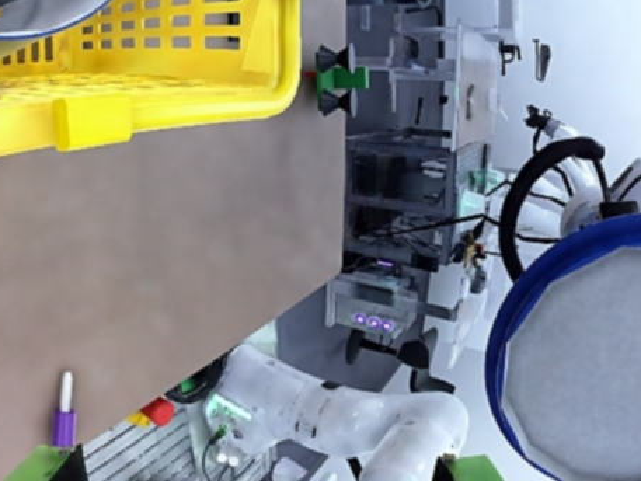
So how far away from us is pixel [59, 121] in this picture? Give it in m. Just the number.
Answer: 0.128
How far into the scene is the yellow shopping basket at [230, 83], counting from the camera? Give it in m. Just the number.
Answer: 0.241
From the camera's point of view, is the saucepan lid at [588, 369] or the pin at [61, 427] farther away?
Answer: pin
